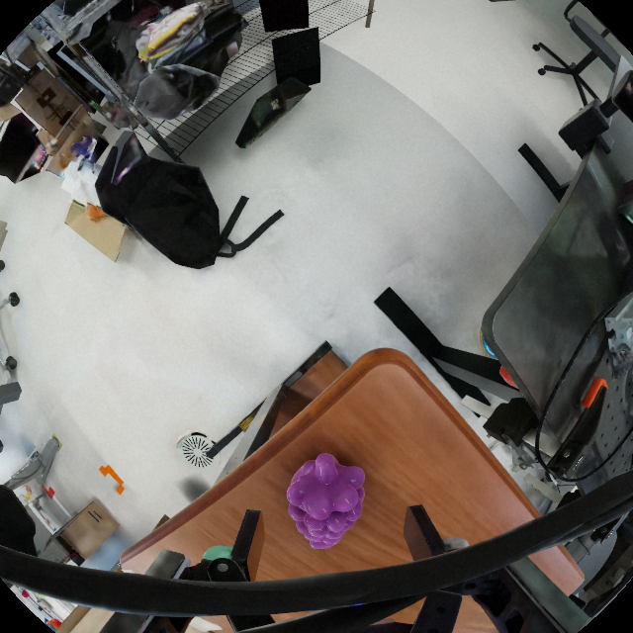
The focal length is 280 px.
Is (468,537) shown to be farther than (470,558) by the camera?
Yes

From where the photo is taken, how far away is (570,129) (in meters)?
0.215

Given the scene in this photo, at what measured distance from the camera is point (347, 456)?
0.499ft

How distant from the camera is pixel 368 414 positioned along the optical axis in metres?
0.152

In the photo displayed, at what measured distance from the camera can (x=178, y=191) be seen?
2.353 ft

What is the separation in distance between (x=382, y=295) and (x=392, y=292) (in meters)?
0.033

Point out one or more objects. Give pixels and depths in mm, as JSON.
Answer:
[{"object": "rucksack", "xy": [192, 212], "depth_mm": 771}]

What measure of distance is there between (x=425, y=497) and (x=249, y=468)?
0.117 metres

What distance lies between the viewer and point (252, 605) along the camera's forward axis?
0.64 inches

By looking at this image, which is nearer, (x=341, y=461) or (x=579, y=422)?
(x=341, y=461)

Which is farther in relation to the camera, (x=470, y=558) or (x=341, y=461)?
(x=341, y=461)

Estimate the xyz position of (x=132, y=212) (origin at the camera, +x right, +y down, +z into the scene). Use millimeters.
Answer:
(-581, -329, 718)

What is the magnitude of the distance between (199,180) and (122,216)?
0.287 metres

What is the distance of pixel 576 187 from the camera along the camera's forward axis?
0.196 m

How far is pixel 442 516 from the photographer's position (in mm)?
152

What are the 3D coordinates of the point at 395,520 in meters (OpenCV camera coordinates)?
(0.053, 0.139, 0.152)

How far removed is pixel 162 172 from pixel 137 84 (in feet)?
1.014

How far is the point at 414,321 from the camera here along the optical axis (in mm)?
858
